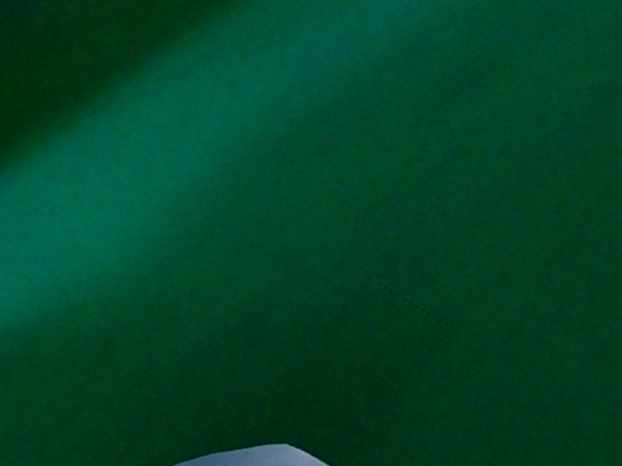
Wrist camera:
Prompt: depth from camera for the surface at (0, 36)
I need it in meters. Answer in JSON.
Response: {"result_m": 0.214}

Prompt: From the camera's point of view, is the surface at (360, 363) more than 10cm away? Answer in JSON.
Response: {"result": true}

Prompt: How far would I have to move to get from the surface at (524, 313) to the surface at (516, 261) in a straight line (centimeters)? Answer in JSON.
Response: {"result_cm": 1.4}

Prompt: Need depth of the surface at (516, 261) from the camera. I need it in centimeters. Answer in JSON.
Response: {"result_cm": 19.3}

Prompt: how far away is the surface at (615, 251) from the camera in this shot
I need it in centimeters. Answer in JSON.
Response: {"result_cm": 19.5}

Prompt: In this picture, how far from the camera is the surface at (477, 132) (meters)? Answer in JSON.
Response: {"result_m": 0.207}

